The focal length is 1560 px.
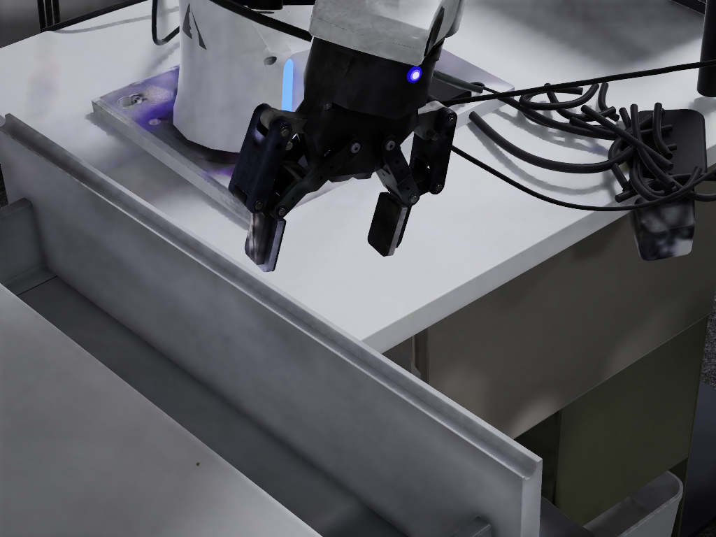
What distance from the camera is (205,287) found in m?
1.146

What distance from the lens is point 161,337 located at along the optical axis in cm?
123.8

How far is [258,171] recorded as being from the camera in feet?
2.937

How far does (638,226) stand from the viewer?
4.391ft

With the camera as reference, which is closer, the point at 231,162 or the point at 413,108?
the point at 413,108

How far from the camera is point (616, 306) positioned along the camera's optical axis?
5.000ft

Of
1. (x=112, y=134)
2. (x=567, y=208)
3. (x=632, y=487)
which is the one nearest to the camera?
(x=567, y=208)

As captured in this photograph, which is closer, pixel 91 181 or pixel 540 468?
pixel 540 468

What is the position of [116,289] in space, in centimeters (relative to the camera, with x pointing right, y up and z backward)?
(-19.6, -1.7, -126.3)

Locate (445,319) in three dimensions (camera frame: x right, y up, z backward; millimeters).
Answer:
(75, -44, -1346)

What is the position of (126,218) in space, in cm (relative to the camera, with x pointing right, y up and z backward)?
(-17.7, 3.8, -119.4)

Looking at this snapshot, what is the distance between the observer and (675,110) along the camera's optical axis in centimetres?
142.1

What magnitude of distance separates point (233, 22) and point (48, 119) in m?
0.251

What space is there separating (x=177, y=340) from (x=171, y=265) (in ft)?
0.249

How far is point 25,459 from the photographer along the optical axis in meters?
0.861

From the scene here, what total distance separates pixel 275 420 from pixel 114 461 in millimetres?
305

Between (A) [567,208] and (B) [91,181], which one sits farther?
(A) [567,208]

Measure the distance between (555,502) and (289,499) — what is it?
1.977 ft

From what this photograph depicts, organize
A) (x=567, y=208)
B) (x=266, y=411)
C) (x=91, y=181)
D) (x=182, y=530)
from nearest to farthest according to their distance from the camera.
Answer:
(x=182, y=530) → (x=266, y=411) → (x=91, y=181) → (x=567, y=208)

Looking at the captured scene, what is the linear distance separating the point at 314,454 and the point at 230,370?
9.7 cm

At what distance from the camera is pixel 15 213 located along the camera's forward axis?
130.8 cm

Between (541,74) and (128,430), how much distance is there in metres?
0.749

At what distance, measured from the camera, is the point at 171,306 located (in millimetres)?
1202
